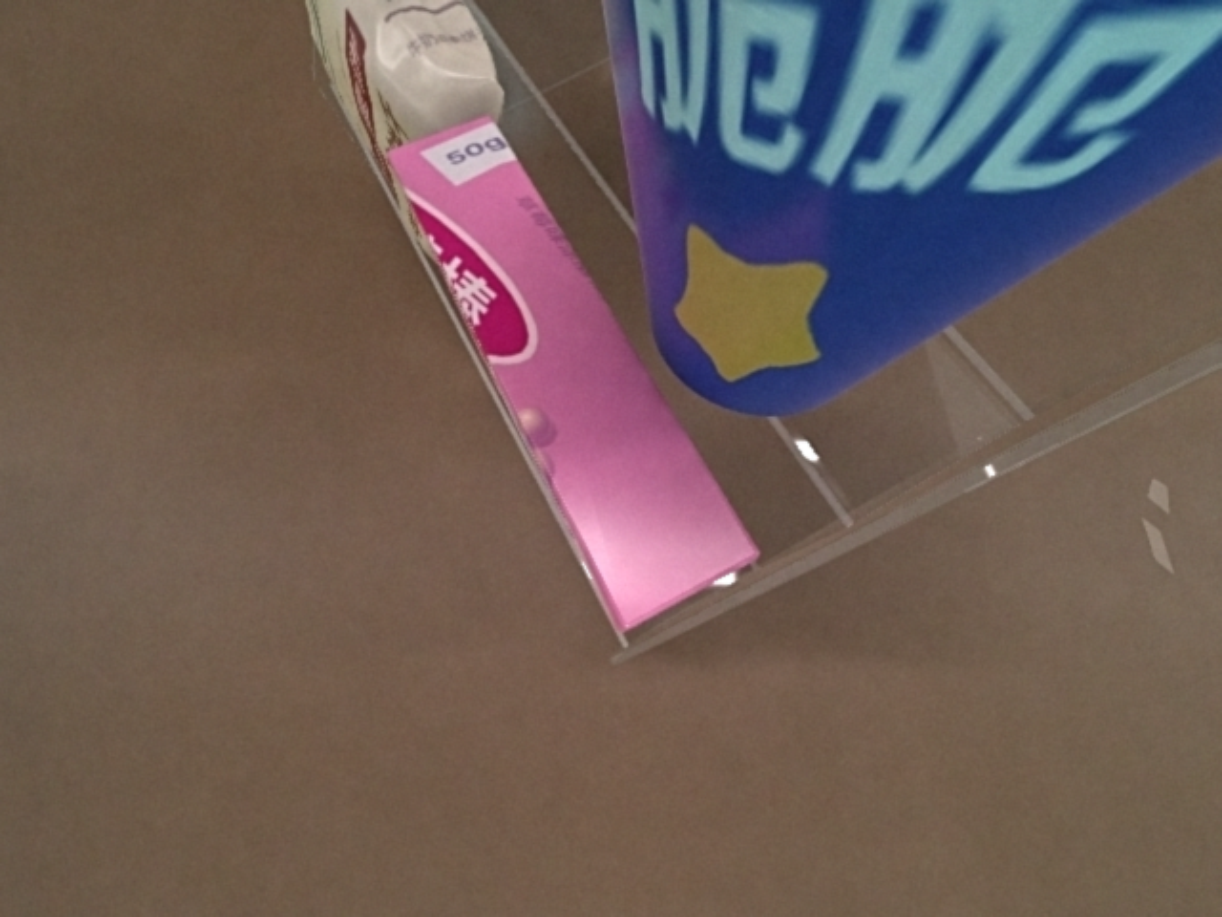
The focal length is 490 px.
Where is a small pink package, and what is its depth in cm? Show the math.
Location: (604, 430)
Opposite edges: (500, 393), (623, 332)
Apparent size = sqrt((623 - 500)^2 + (393 - 332)^2) = 137 px
Physical size: about 3.1 cm
Distance = focal length * physical size / apparent size = 490 * 3.1 / 137 = 11.1 cm
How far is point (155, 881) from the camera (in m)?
0.203
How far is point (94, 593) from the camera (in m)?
0.242
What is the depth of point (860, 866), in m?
0.182
